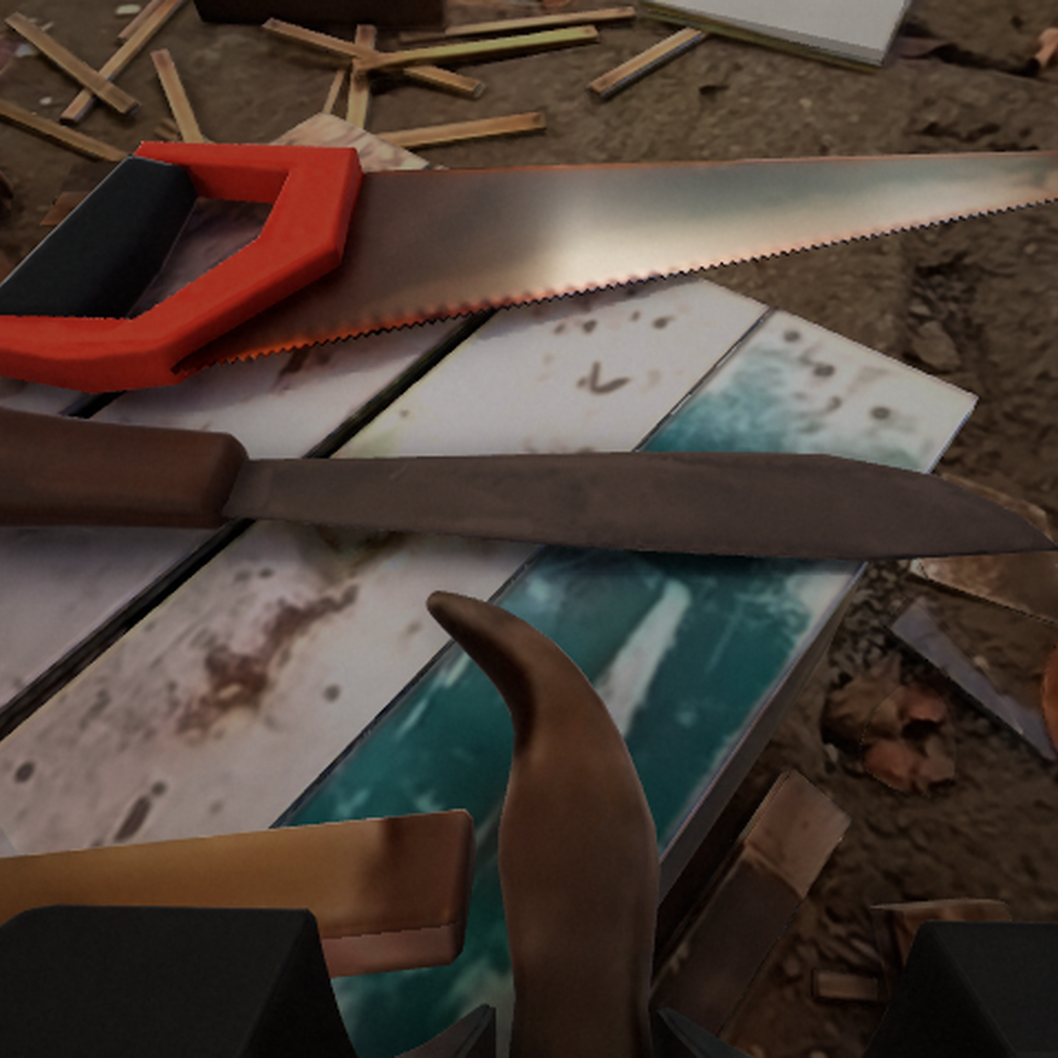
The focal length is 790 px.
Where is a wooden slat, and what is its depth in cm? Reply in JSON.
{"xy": [382, 69], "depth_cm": 86.1}
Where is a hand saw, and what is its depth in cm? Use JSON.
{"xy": [373, 239], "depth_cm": 31.3}
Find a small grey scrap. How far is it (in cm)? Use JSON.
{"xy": [935, 640], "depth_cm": 58.9}
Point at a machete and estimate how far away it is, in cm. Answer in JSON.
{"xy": [739, 512], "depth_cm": 22.9}
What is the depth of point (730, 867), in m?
0.47
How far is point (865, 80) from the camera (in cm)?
84.8
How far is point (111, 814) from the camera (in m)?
0.21
